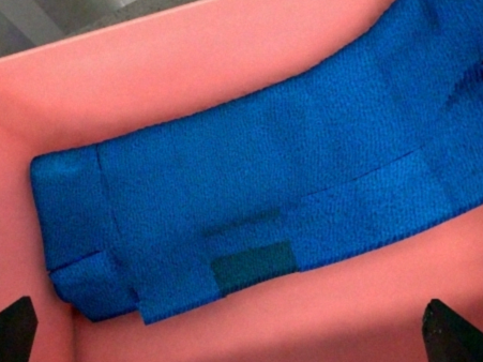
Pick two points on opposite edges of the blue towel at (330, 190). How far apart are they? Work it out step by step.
Real span ≈ 12.0 cm
Endpoints: (282, 80), (359, 254)
Apparent span = sqrt((359 - 282)^2 + (254 - 80)^2) = 190 px
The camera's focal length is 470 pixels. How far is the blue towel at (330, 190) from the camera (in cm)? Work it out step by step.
Depth = focal length * real span / apparent span = 470 * 12.0 / 190 = 29.7 cm
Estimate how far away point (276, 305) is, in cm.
29.6
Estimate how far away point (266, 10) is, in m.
0.270
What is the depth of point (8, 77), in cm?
28.4
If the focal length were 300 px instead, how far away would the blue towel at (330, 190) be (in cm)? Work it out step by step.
Depth = focal length * real span / apparent span = 300 * 12.0 / 190 = 18.9 cm
